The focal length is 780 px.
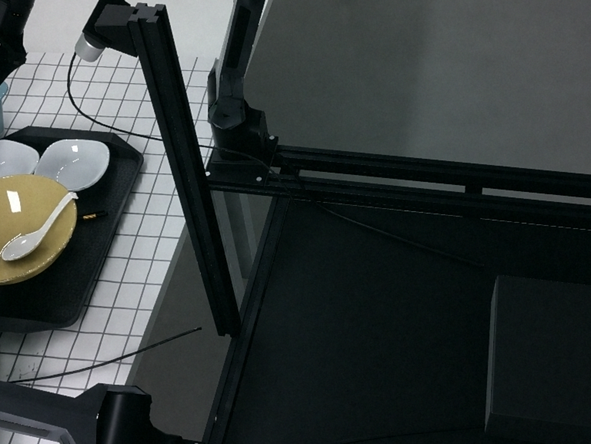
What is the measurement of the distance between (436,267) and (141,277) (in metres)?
0.478

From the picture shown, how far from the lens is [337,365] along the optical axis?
117.6 cm

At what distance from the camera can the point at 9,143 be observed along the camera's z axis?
4.689ft

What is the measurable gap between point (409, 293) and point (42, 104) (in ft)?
2.654

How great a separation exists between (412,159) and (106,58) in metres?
0.672

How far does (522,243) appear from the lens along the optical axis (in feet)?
4.248

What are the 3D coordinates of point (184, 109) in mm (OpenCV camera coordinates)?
(-125, -127, 886)

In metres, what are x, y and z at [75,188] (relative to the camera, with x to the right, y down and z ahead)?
(-0.381, -0.058, 1.378)

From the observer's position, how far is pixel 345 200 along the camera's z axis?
1.379 metres

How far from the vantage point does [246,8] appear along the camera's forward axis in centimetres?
116.0

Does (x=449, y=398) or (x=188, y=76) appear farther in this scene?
(x=188, y=76)

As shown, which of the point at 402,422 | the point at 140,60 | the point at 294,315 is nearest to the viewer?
the point at 140,60

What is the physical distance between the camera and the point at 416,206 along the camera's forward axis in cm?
135.7

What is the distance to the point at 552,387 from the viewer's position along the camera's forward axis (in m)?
1.050

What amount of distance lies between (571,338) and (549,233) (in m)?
0.256

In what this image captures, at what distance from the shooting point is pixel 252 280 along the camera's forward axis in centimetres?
129.5

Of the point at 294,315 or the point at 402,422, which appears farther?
the point at 294,315
